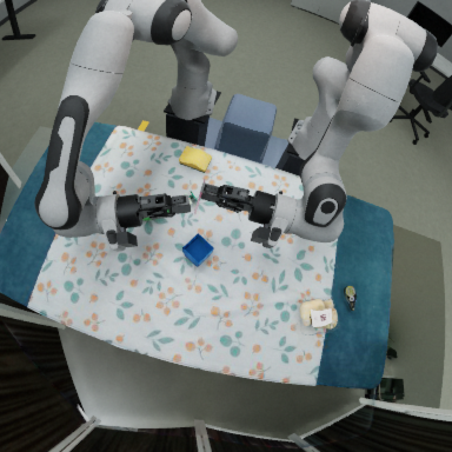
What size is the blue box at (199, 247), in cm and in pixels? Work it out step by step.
Actual span: about 7.1 cm
Endpoints: (188, 259), (206, 241)
Span in pixels = sqrt((206 - 188)^2 + (259 - 241)^2) = 25 px
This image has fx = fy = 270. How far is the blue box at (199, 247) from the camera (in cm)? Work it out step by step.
Distance = focal length * actual span / span in pixels = 270 * 7.1 / 25 = 76.7 cm
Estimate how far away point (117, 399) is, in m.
1.075
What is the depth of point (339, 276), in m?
0.856
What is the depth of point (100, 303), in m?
0.633
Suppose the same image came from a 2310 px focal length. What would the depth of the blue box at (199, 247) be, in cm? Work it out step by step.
Distance = focal length * actual span / span in pixels = 2310 * 7.1 / 25 = 656.0 cm
